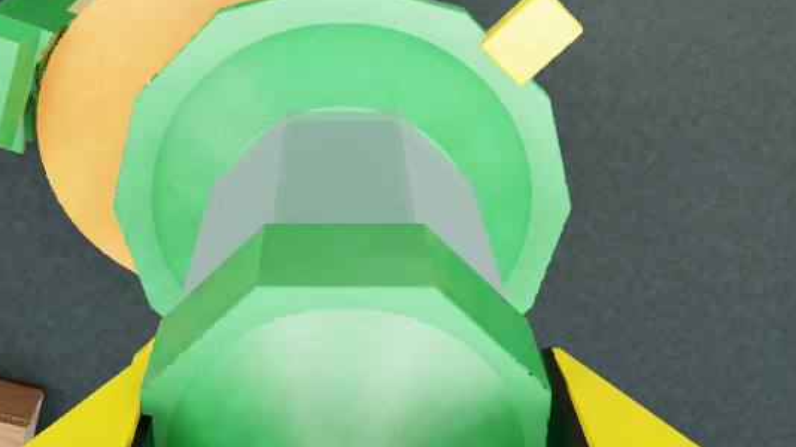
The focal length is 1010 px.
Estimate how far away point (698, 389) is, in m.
0.463
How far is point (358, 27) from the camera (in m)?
0.224
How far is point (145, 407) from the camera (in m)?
0.153
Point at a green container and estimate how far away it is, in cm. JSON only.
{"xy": [307, 255], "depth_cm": 15.3}
